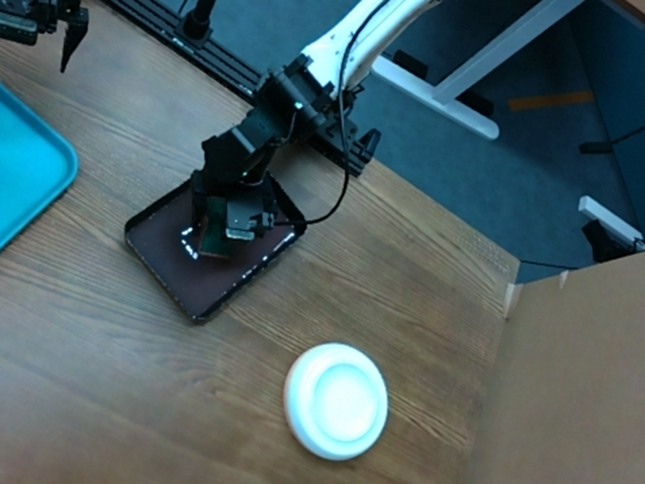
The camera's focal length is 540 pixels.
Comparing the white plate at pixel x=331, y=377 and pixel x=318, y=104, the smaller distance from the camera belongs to pixel x=318, y=104.
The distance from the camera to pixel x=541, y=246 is 2377 millimetres.
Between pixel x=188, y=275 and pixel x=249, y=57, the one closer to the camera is pixel x=188, y=275.
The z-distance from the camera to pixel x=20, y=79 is 790 millimetres.
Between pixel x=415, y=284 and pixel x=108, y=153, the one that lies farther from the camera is pixel x=415, y=284.
